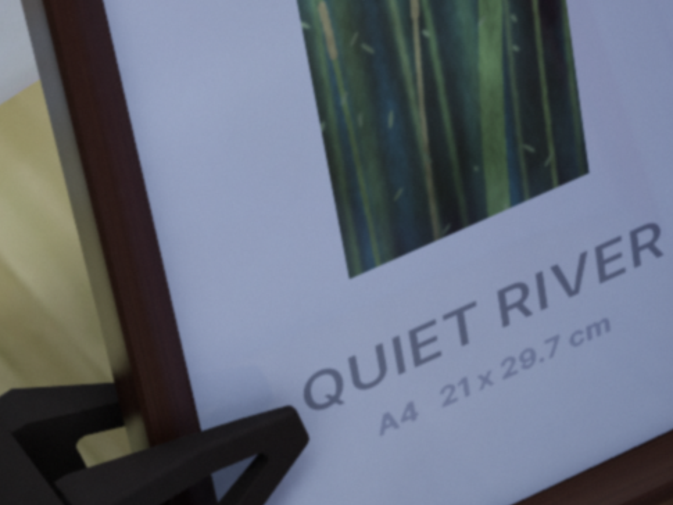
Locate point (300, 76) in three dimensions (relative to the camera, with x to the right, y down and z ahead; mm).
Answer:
(-10, -49, 988)

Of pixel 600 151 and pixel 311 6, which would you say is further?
pixel 600 151

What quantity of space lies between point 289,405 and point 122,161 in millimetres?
107

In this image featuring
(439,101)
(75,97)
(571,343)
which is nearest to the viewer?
(75,97)

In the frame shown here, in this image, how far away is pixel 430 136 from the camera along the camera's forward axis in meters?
1.021

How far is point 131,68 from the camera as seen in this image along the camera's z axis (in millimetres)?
959

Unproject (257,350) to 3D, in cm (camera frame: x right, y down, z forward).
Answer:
(-2.3, 2.9, 103.0)

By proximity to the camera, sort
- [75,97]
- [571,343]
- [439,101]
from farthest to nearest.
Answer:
[571,343]
[439,101]
[75,97]

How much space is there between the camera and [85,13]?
3.063ft

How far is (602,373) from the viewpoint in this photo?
3.613 feet

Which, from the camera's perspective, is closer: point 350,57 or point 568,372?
point 350,57

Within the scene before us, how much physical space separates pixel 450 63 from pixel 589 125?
5.8 centimetres

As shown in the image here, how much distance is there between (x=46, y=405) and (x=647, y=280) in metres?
0.195

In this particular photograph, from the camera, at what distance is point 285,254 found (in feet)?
3.337

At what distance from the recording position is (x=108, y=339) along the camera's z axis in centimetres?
100.9

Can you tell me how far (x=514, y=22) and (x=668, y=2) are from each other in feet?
0.173

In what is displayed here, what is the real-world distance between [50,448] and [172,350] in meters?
0.052

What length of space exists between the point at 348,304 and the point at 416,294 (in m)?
0.023

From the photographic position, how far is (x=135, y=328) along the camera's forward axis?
990 millimetres

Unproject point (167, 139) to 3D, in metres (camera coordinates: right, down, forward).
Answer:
(-0.047, -0.031, 0.977)

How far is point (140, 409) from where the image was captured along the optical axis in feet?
3.309

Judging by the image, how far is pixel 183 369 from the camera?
1.017 metres

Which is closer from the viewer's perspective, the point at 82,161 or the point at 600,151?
the point at 82,161
